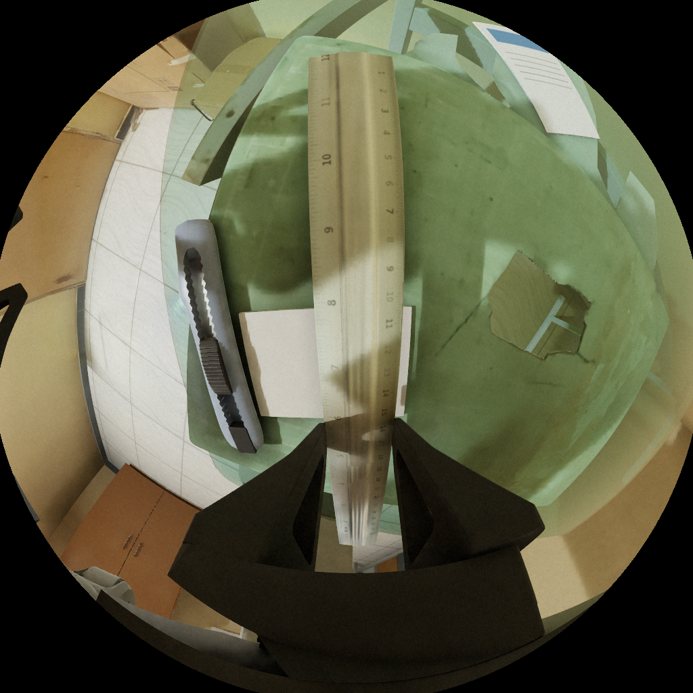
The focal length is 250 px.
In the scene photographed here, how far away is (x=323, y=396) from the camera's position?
10.1cm

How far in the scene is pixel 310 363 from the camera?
0.129m

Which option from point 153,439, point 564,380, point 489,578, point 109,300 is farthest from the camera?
point 153,439

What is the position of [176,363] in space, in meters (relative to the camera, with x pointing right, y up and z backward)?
(-0.820, -0.083, -0.989)

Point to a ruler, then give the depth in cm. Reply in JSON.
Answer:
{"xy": [359, 404], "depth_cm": 10.0}

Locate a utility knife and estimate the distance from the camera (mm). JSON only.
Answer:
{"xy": [225, 377], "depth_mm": 121}

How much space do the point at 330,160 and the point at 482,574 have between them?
0.113 meters

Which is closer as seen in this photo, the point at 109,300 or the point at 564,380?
the point at 564,380

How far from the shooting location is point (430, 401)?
13.9 centimetres

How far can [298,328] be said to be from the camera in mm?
121

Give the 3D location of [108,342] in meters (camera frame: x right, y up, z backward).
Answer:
(-1.394, 0.026, -0.963)

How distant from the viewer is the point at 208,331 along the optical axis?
0.119 m

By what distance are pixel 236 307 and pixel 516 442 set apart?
0.719ft

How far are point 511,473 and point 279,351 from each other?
0.224m

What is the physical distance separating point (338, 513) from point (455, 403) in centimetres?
10.7

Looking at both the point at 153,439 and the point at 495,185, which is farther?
the point at 153,439

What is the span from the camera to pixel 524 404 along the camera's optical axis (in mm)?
140

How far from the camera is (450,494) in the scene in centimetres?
4.6

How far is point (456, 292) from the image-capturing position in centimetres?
11.4
